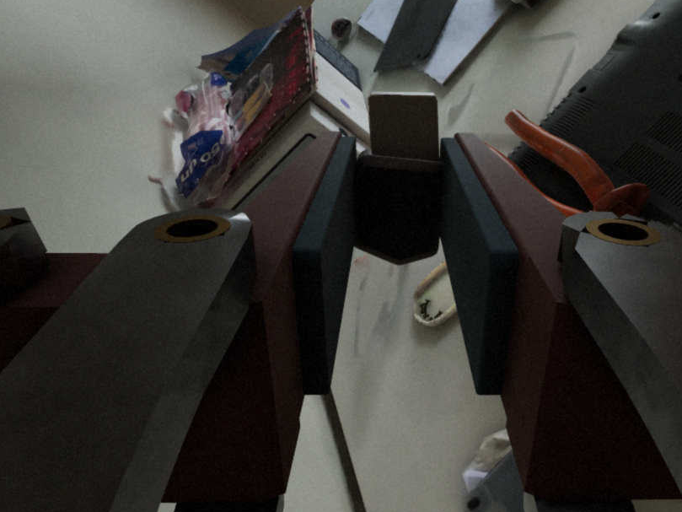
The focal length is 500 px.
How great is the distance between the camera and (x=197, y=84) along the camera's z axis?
700 millimetres

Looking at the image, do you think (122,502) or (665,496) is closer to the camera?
(122,502)

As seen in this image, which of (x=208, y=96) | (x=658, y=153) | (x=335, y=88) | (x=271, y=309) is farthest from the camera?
(x=208, y=96)

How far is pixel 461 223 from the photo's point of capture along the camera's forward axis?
72mm

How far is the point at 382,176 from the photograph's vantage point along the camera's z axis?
9.8 cm

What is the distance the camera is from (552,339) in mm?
40

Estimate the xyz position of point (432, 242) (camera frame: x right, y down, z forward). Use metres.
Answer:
(0.019, -0.003, 0.103)

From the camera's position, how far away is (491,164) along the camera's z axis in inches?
3.10

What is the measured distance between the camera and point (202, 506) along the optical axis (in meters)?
0.05

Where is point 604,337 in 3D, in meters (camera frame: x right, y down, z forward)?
(0.018, 0.005, 0.031)

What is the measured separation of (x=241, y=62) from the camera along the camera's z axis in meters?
0.77

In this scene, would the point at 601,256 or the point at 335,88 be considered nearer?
the point at 601,256

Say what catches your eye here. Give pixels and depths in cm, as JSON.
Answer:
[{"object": "small black usb dongle", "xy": [388, 227], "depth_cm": 10.2}, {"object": "orange handled pliers", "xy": [639, 196], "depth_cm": 25.0}]

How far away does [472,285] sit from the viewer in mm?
62

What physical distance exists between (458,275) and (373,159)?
3.3 cm

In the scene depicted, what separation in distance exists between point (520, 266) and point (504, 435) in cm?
27.9

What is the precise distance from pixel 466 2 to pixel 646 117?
1.033 ft
